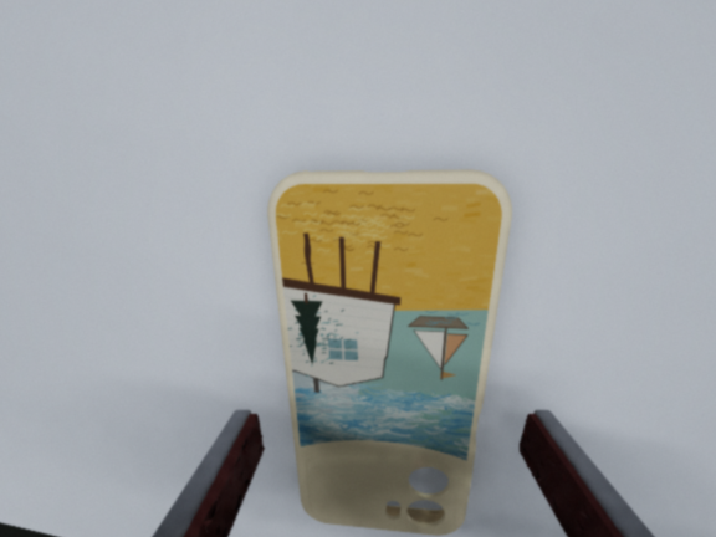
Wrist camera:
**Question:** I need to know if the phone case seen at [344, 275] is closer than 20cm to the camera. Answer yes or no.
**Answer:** yes

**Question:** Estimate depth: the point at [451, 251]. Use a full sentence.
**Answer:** The camera depth at the point at [451, 251] is 9.5cm.

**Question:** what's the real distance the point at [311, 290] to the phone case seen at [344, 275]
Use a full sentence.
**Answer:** Measured in 3D, the distance from the point at [311, 290] to the phone case seen at [344, 275] is 1.4cm.

